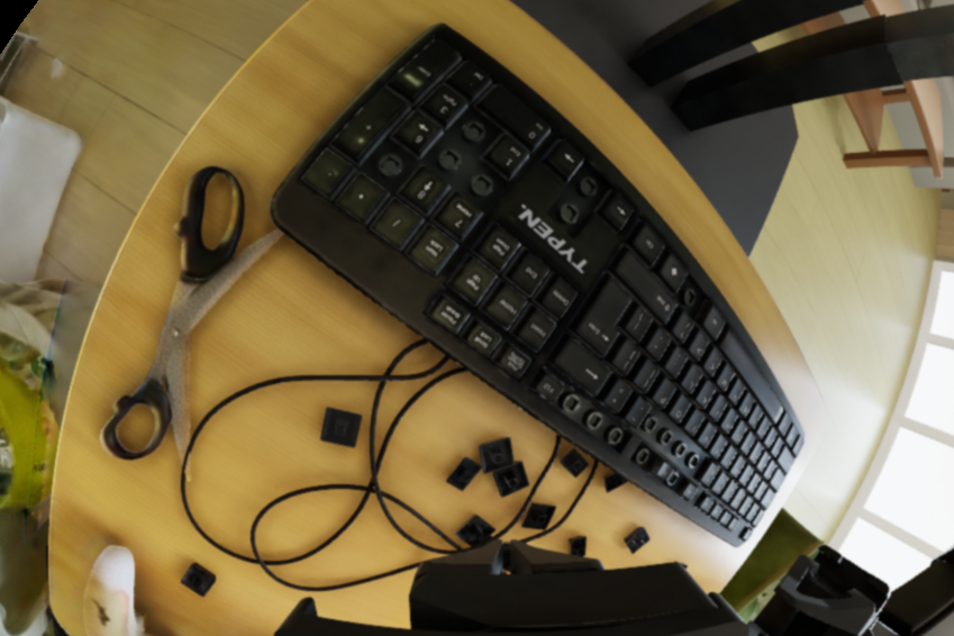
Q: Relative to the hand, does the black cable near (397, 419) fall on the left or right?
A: left
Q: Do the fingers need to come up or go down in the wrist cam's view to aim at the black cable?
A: up
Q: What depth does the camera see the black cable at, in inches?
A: 7.7
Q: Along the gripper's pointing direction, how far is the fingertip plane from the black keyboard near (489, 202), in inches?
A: 0.7
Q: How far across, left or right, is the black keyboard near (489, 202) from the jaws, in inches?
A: left: 0.3
